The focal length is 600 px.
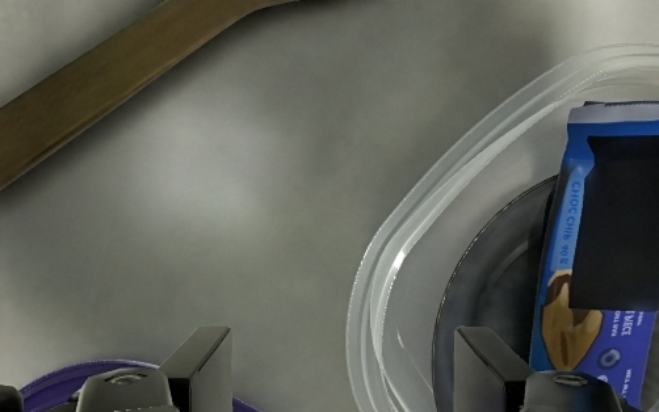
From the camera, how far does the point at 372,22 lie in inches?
8.86

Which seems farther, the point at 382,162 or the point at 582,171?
the point at 382,162

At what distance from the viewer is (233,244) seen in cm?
22.4

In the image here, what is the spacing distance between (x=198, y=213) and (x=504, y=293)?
0.12 m

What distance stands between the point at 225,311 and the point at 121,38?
10.5 centimetres

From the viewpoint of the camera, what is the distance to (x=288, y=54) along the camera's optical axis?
22.3 centimetres

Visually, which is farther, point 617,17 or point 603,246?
point 617,17

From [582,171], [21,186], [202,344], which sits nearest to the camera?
[202,344]

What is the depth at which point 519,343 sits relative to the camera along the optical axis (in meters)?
0.23

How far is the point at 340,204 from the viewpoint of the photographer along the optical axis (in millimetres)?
227

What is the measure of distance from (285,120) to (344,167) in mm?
28

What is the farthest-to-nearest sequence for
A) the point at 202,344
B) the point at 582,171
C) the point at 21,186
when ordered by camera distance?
the point at 21,186 → the point at 582,171 → the point at 202,344

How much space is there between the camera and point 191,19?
21.1 cm

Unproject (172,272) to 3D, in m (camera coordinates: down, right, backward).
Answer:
(0.025, -0.058, -0.222)

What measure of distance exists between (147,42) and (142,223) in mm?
65

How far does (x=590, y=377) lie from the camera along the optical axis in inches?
3.36

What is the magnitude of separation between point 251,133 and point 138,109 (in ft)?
0.14

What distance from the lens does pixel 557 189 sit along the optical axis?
0.640 feet

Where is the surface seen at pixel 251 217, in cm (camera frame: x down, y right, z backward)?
(0.4, -2.9, -22.4)

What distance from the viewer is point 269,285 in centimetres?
22.5

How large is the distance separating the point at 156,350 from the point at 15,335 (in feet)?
0.17

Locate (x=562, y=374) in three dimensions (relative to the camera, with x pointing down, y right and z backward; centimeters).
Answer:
(2.4, 3.4, -8.7)

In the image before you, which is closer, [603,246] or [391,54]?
[603,246]
